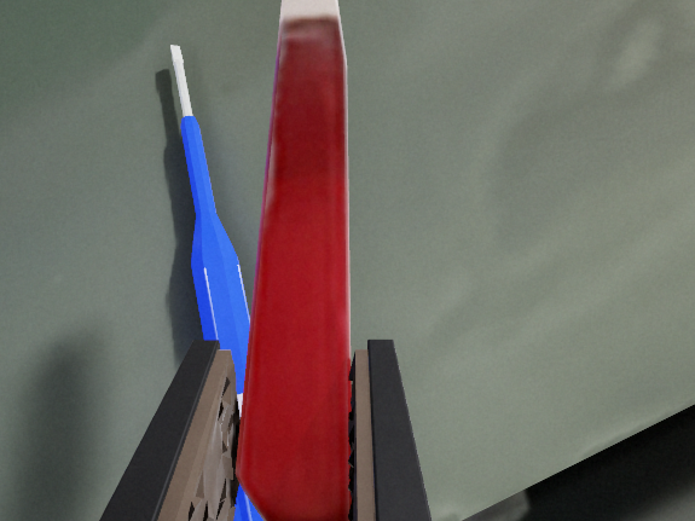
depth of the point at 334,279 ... 0.087 m.
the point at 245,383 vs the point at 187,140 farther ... The point at 187,140.
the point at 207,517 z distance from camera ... 0.067 m.
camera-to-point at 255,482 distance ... 0.080 m.
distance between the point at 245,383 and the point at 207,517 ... 0.022 m.
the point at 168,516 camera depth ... 0.058 m.
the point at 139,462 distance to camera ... 0.064 m.
